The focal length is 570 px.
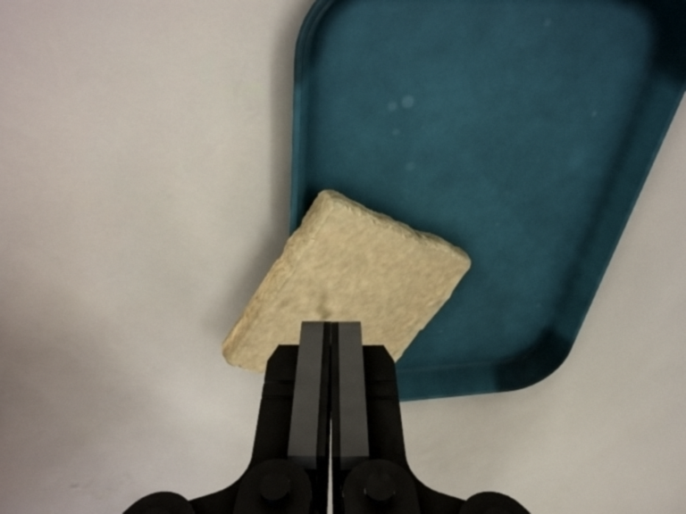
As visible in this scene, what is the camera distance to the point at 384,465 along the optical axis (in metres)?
0.10

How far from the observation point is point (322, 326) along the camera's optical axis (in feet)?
0.41

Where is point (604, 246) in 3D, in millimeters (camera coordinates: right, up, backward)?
(136, 5, -297)

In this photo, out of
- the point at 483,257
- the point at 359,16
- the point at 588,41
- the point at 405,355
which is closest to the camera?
the point at 359,16

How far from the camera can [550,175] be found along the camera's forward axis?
0.28m

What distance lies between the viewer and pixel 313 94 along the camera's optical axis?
23.2 cm

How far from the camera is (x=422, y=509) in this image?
96 millimetres

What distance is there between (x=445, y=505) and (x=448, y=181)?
0.634 ft

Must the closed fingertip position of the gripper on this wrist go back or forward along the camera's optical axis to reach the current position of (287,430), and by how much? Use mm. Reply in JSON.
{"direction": "back", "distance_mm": 22}

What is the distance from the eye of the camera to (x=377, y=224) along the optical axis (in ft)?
0.81

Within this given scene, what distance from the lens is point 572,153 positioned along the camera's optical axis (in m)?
0.27

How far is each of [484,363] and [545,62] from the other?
0.19 metres

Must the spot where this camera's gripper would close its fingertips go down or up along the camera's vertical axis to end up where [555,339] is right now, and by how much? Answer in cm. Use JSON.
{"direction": "down", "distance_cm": 2.4}

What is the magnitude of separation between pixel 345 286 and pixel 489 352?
0.13 m

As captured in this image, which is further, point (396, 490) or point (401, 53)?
point (401, 53)

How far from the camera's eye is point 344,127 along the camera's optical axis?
244 mm

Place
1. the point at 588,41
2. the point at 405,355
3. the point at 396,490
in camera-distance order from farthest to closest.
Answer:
the point at 405,355, the point at 588,41, the point at 396,490

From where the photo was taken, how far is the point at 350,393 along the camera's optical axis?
11.1 cm

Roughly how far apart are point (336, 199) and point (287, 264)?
1.45 inches

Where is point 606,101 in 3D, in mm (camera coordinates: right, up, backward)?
(120, 71, -260)

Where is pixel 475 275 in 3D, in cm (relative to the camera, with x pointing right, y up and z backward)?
(7.2, -1.0, -31.0)

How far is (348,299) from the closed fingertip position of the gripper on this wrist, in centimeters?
13.8

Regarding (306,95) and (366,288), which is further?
(366,288)

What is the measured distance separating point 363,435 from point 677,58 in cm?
22.8

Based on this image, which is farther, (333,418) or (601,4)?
(601,4)

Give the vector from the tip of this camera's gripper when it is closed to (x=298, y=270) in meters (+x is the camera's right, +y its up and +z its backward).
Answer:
(-0.017, 0.020, -0.117)
